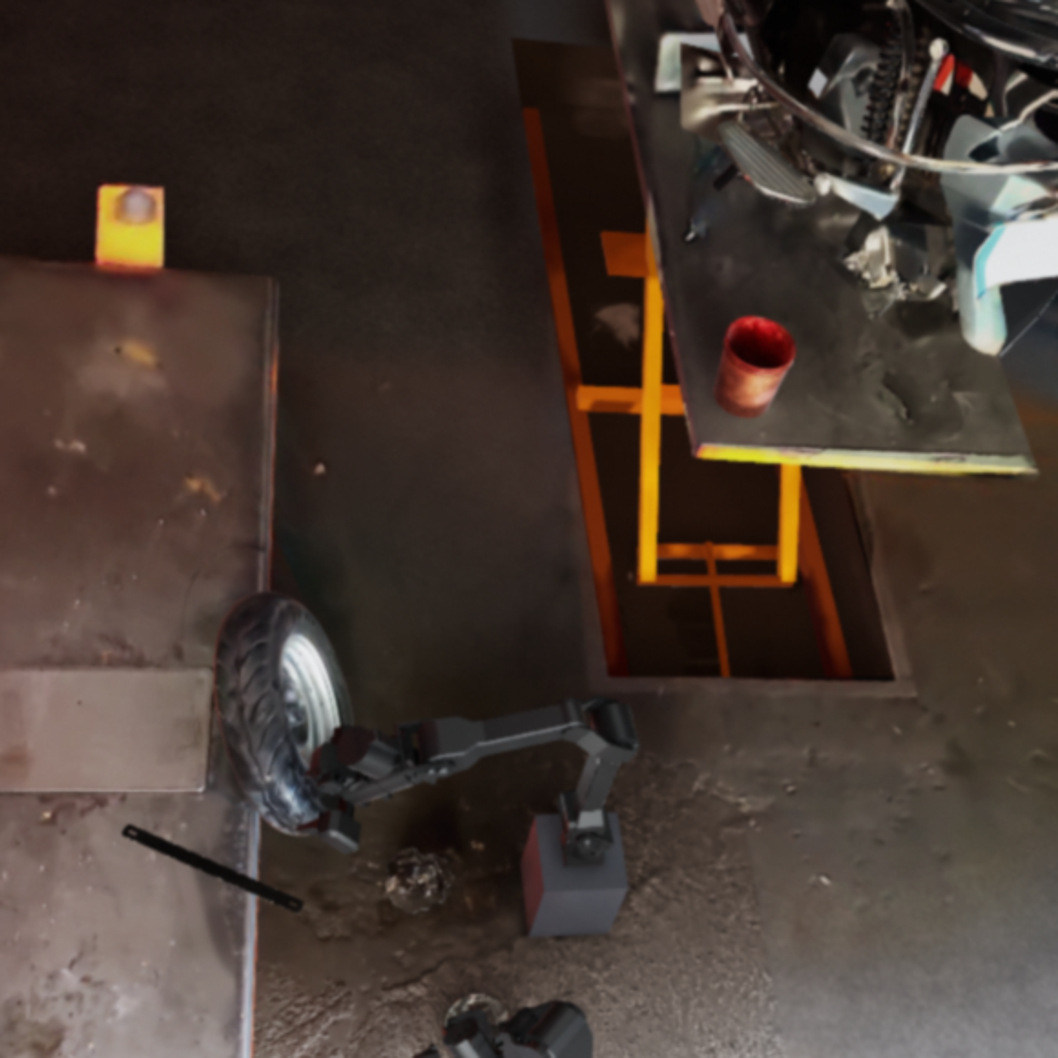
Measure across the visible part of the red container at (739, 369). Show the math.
Physical size: about 15.5 cm
Edges: (737, 415), (769, 319)
Apparent size = sqrt((769 - 737)^2 + (415 - 319)^2) = 101 px
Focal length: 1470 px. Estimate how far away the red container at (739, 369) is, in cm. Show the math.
Distance = focal length * physical size / apparent size = 1470 * 15.5 / 101 = 225.6 cm
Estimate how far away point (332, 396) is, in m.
3.08
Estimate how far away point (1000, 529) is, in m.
3.27
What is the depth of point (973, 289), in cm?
195.6
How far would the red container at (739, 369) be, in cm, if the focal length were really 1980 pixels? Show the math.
Distance = focal length * physical size / apparent size = 1980 * 15.5 / 101 = 303.9 cm
